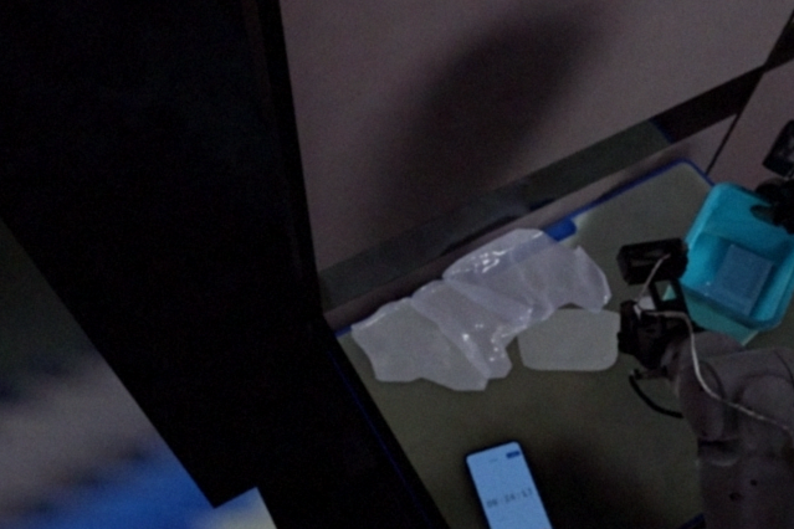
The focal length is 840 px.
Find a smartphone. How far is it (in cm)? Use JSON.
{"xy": [491, 482], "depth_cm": 106.2}
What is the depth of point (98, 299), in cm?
101.7
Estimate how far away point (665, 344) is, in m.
0.876
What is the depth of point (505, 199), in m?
1.141
